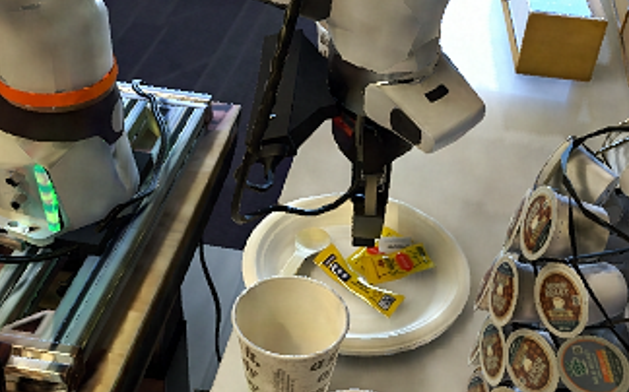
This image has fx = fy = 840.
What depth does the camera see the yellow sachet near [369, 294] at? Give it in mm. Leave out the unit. 808
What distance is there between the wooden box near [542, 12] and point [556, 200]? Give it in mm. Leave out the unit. 690
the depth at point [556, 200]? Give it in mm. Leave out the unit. 522
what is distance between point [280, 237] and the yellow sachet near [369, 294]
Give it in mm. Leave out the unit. 118
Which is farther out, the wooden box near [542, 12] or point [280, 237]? wooden box near [542, 12]
